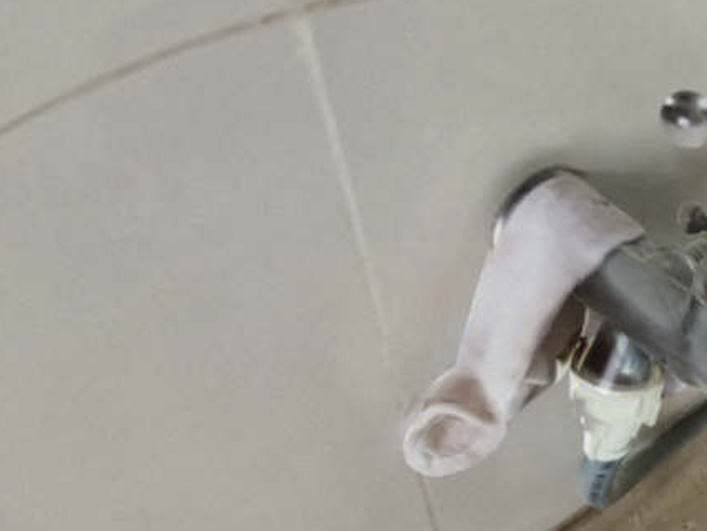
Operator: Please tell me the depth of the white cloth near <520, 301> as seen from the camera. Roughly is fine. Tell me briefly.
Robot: 15 cm or so.
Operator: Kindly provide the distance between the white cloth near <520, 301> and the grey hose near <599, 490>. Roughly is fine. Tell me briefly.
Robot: 10 cm or so.
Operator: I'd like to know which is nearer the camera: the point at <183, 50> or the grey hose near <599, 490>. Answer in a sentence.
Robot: It looks like the point at <183, 50> is nearer.
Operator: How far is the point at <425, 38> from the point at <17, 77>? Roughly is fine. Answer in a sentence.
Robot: The distance is about 10 cm.
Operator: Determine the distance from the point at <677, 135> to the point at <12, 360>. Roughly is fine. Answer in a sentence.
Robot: It's about 16 cm.
